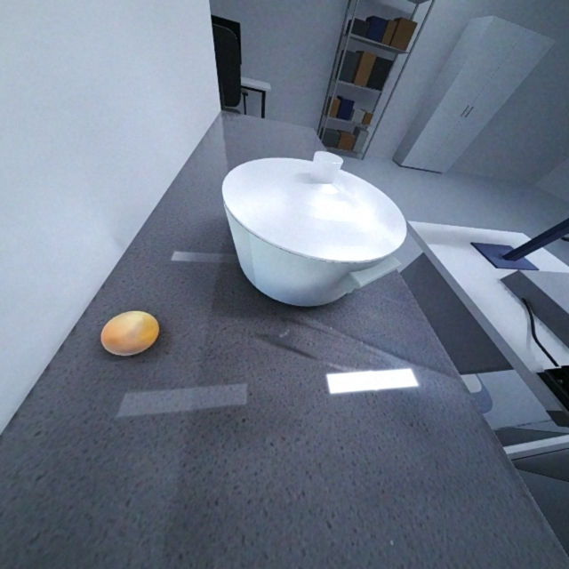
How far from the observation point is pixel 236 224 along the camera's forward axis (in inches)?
7.24

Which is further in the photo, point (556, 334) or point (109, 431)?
point (556, 334)

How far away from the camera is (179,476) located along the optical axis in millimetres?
156

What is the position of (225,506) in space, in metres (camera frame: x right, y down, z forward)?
(-0.054, 0.203, 0.150)

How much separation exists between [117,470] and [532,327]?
2.963ft

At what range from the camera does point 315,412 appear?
0.661 ft

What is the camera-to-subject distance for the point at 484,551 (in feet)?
0.521

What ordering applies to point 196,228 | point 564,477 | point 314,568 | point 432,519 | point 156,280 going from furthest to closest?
1. point 564,477
2. point 196,228
3. point 156,280
4. point 432,519
5. point 314,568

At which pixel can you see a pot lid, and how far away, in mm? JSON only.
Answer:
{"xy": [324, 203], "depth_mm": 192}

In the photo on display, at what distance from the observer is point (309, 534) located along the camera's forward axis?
149 mm

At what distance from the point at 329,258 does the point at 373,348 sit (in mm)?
189

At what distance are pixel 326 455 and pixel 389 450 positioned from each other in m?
0.077

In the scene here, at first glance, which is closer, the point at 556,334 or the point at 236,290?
the point at 236,290

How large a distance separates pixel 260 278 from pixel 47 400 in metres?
0.257

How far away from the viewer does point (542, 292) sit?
1.607ft

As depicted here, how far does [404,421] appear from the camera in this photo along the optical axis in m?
0.210

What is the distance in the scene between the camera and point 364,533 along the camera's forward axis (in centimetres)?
15.4

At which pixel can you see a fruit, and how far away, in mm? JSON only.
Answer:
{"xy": [132, 324], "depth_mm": 184}

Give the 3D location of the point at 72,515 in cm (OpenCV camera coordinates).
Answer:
(-17.5, 19.0, 13.6)
